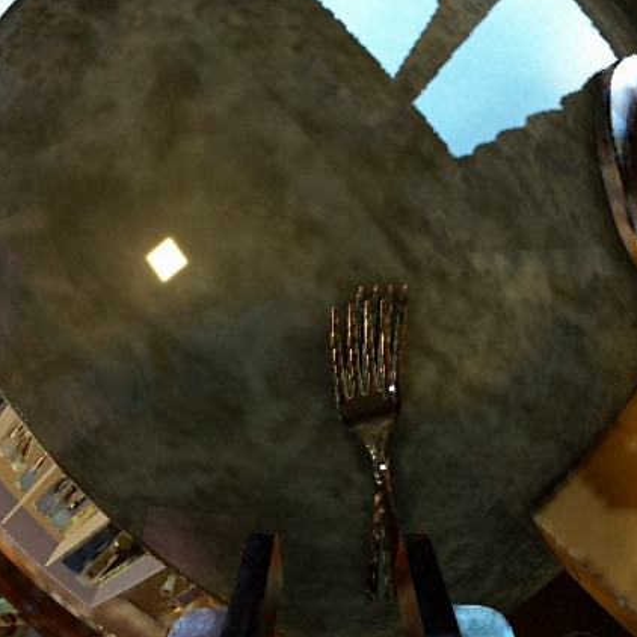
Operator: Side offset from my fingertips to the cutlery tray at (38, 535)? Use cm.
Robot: 35.4 cm to the left
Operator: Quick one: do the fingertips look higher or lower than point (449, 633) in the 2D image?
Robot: higher
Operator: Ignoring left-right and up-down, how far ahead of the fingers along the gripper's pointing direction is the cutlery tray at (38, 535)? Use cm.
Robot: ~14.2 cm
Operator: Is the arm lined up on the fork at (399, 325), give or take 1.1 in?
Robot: no
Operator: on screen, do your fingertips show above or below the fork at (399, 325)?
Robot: below
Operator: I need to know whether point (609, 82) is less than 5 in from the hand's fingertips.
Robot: no
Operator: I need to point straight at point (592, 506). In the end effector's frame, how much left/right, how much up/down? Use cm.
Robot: 14.8 cm to the right, 5.9 cm down
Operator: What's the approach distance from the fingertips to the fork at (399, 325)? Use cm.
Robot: ~6.4 cm
